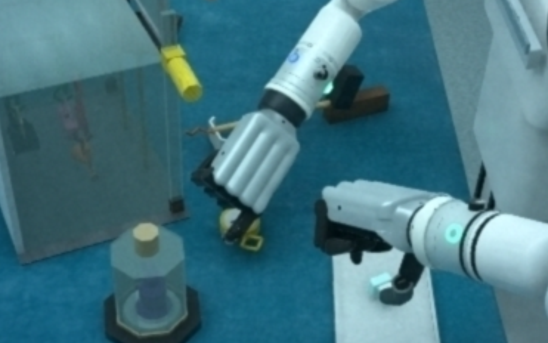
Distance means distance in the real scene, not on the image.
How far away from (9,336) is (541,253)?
58.1 centimetres

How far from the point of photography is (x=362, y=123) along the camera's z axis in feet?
4.291

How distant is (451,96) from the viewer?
101.29 inches

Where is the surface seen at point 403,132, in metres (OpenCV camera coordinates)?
(0.175, -0.053, 1.296)

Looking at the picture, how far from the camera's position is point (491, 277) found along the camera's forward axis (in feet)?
2.389

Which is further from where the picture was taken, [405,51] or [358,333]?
[405,51]

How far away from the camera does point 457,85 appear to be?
8.577ft

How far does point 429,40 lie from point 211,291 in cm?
59.9

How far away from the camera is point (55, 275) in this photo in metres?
1.085

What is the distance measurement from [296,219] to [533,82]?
0.339m

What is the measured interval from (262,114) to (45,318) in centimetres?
31.6

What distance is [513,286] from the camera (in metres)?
0.713

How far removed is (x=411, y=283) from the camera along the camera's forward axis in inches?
34.07

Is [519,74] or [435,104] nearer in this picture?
[519,74]

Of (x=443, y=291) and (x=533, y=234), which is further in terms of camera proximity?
(x=443, y=291)

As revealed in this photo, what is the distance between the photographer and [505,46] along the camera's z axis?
106.8 cm

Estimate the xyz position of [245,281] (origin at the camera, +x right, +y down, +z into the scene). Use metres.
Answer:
(-0.031, 0.123, 1.086)
